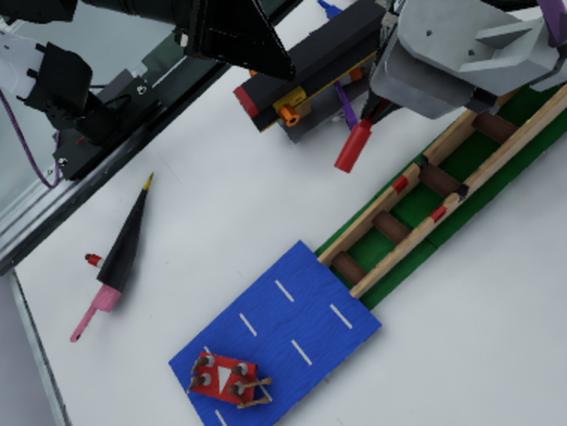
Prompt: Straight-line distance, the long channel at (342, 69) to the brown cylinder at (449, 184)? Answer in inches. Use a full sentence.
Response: The long channel at (342, 69) and the brown cylinder at (449, 184) are 7.1 inches apart.

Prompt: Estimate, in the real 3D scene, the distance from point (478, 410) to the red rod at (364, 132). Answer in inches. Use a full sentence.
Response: Between point (478, 410) and the red rod at (364, 132), the distance is 10.7 inches.

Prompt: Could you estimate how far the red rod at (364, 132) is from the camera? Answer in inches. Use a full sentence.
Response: Measured from the camera, the red rod at (364, 132) is 13.1 inches away.

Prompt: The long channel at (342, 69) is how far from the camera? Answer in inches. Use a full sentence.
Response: The depth of the long channel at (342, 69) is 17.3 inches.

